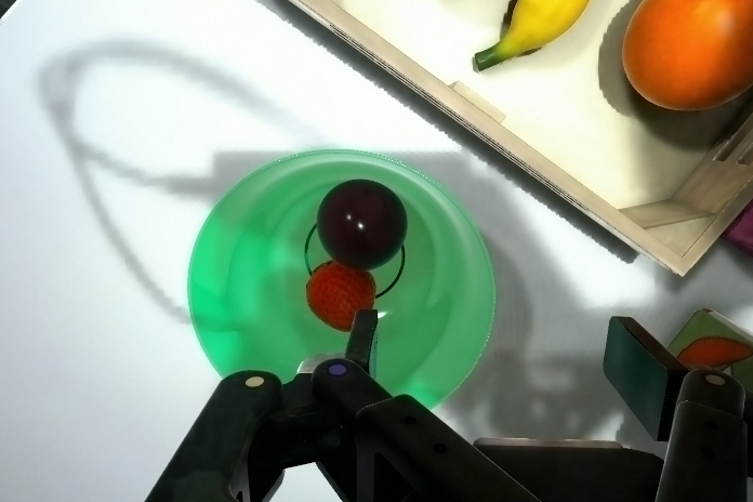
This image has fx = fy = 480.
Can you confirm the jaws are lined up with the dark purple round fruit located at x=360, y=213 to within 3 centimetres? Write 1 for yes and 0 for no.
0
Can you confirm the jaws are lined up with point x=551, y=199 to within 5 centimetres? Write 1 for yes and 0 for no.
0
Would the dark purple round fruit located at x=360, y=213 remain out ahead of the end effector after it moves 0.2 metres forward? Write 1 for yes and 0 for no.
0
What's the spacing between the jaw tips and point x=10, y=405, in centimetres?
It measures 37.0 centimetres.
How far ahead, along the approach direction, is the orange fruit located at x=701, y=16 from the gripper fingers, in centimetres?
8.2 centimetres forward.
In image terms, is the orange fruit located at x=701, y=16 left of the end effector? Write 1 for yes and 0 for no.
0
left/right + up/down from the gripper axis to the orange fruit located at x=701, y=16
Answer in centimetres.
It's 10.6 centimetres right and 11.5 centimetres up.
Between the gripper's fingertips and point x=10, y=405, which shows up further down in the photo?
In the photo, point x=10, y=405 appears further down.
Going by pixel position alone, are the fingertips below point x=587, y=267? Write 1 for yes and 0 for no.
1.
